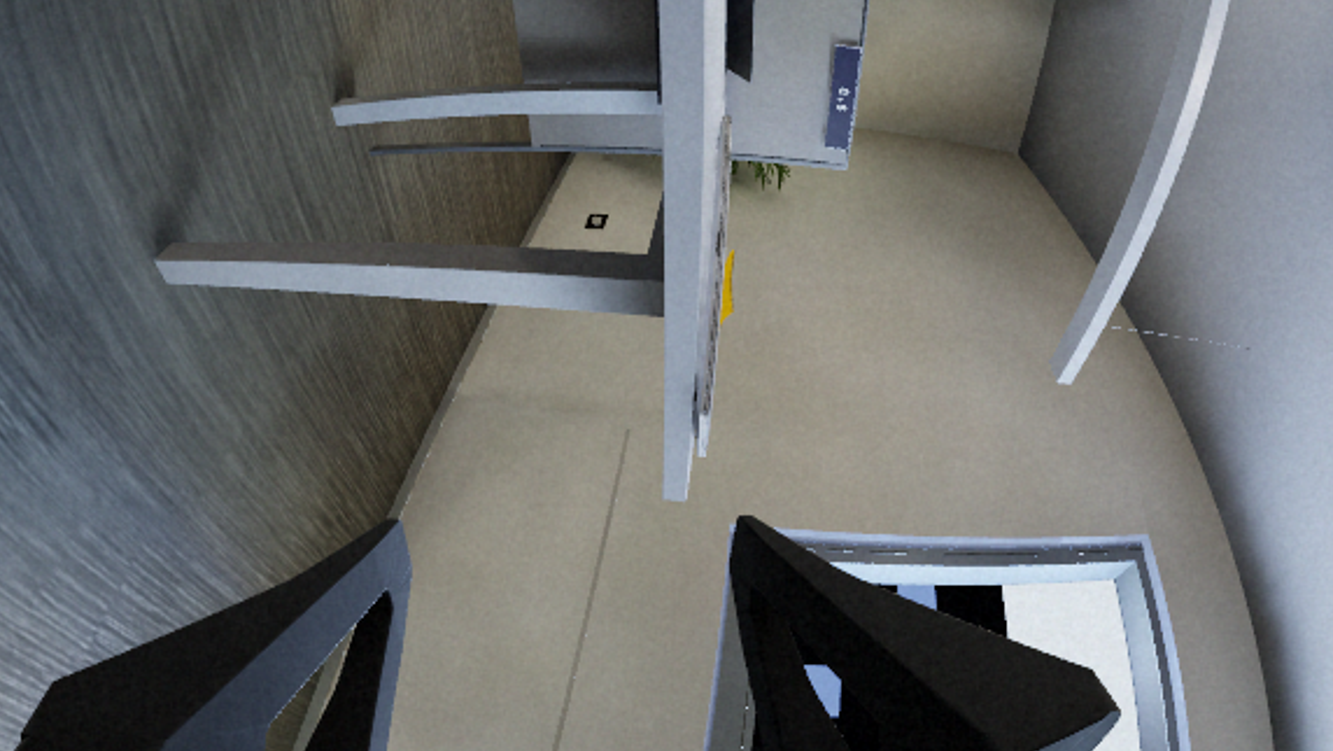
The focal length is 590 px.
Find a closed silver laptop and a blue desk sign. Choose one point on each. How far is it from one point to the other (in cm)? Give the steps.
Closed silver laptop: pixel (716, 236), depth ≈ 53.2 cm
Blue desk sign: pixel (835, 120), depth ≈ 106.5 cm
Difference in the image plane ≈ 50.1 cm
Depth difference = 106.5 - 53.2 = 53.3 cm
Total distance = √(difference in the image plane² + depth difference²) = √(50.1² + 53.3²) = 73.1 cm
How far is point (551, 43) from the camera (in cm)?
109.1
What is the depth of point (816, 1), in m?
0.92
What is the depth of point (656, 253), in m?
0.65
